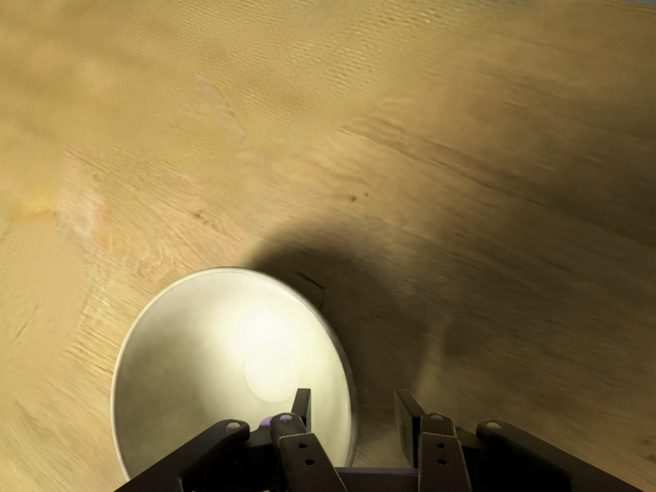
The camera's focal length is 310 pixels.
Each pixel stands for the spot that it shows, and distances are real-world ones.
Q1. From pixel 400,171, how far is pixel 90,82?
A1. 33.0 cm

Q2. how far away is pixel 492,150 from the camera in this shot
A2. 21.9 cm

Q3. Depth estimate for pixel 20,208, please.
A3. 32.6 cm

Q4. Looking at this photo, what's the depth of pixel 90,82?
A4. 32.2 cm

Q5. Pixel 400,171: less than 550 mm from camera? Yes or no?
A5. yes

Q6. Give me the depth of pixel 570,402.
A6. 19.2 cm

